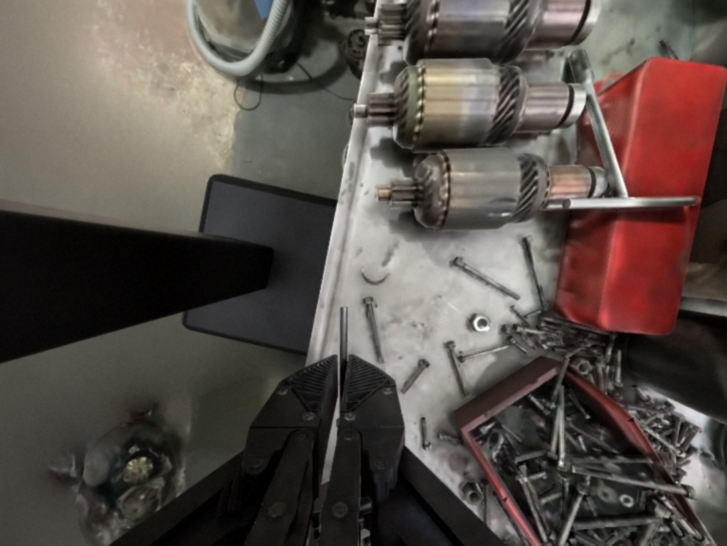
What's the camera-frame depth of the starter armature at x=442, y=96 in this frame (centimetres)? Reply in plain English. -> From where the picture was taken, the starter armature at x=442, y=96 is about 15.9 cm away.
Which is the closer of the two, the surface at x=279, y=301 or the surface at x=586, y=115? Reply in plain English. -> Comparing the surface at x=279, y=301 and the surface at x=586, y=115, the smaller distance from the camera belongs to the surface at x=586, y=115.
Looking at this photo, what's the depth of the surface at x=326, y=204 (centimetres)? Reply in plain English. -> The surface at x=326, y=204 is at a depth of 85.2 cm.
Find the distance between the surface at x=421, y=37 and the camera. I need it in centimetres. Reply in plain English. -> From where the picture was taken, the surface at x=421, y=37 is about 17.0 cm away.
